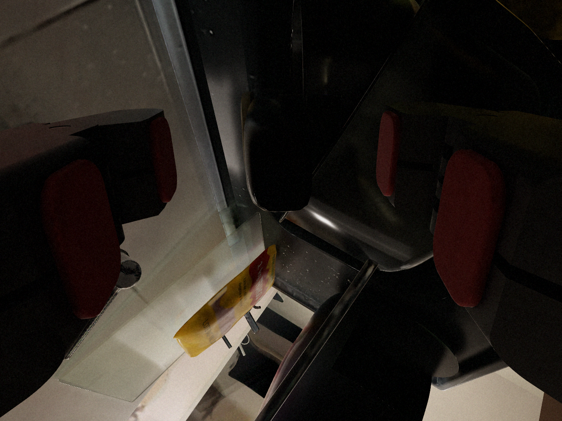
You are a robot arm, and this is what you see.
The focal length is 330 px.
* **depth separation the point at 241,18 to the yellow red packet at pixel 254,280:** 11.8 inches
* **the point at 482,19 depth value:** 8.9 inches
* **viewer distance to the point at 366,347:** 27.5 inches
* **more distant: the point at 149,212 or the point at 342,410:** The point at 342,410
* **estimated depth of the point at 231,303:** 23.4 inches
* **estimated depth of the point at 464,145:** 3.2 inches
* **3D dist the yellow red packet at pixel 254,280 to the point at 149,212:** 19.6 inches
